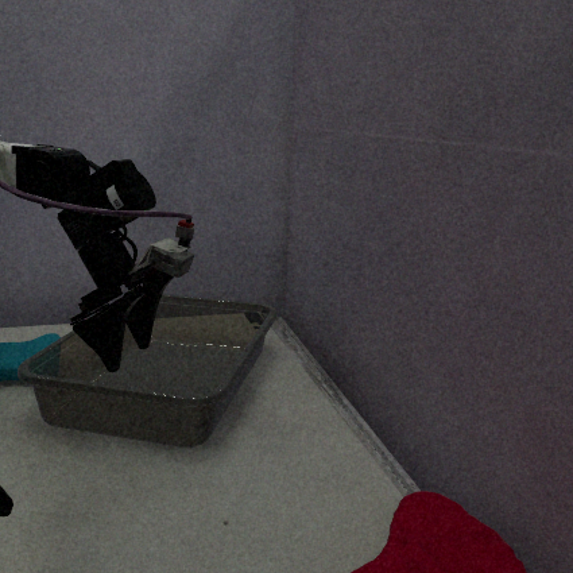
> Give me the range from the camera to the point at column 181, row 57.
Approx. 1.200 metres
> Hey, which is nearer the camera, the point at column 463, row 471 or the point at column 387, row 252?
The point at column 463, row 471
> Of the two, the point at column 459, row 127 and the point at column 91, row 77, which one is farther back?
The point at column 91, row 77
> Less than 0.3 metres between the lens and the point at column 549, row 77?
No
> Quick check: how far is the point at column 91, row 77 from the point at column 181, row 57?
Approx. 0.195 metres
> How far away from the viewer does the point at column 262, row 271 sit?
Approx. 1.389 metres
